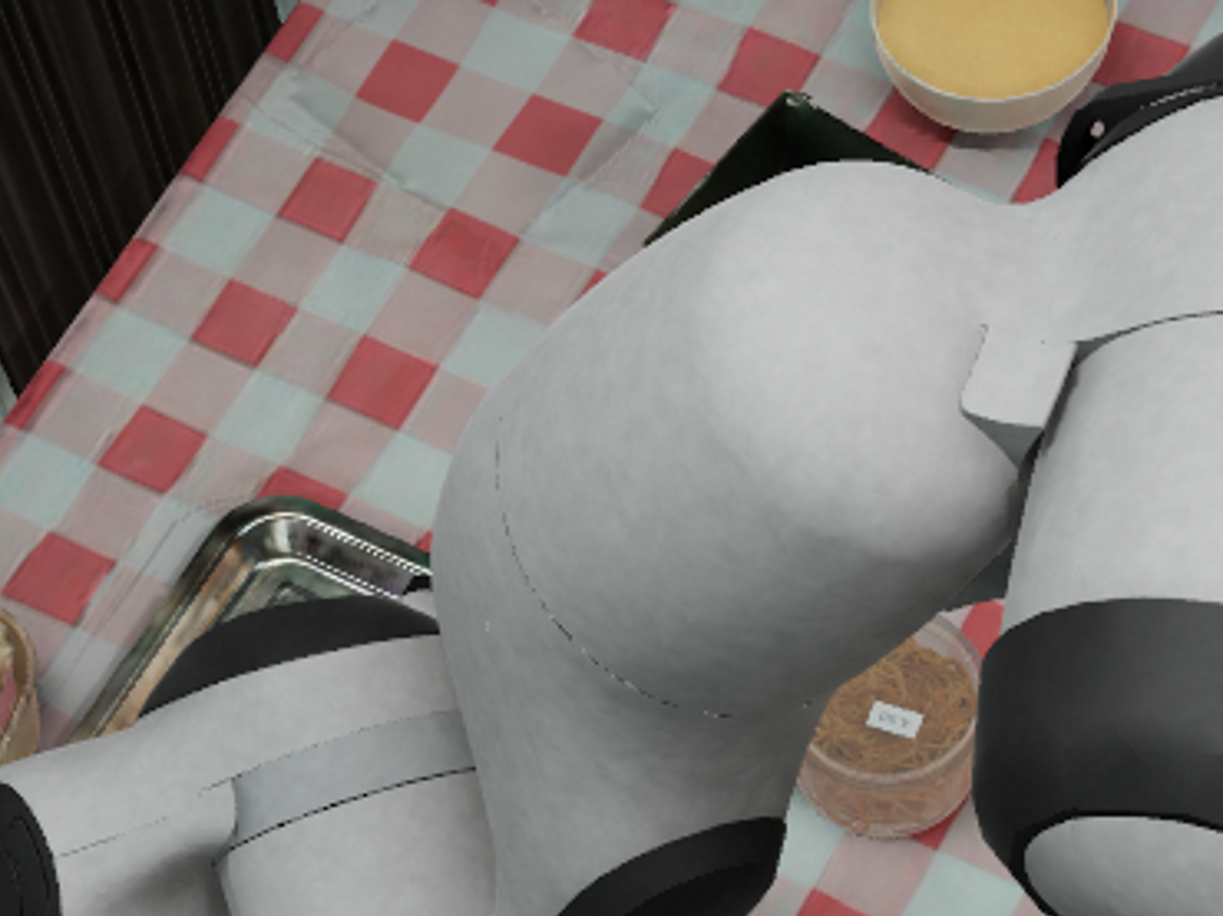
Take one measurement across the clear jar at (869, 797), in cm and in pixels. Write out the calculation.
Actual span ≈ 6.8 cm
Edge pixels: (807, 800), (964, 794)
Span in the image = √((964 - 807)² + (800 - 794)²) = 157 px
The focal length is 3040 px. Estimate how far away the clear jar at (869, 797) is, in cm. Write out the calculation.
Depth = focal length × actual span / span in the image = 3040 × 6.8 / 157 = 131.7 cm
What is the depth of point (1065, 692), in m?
0.572
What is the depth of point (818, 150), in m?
1.424
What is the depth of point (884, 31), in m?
1.466
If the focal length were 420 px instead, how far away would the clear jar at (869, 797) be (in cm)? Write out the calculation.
Depth = focal length × actual span / span in the image = 420 × 6.8 / 157 = 18.2 cm
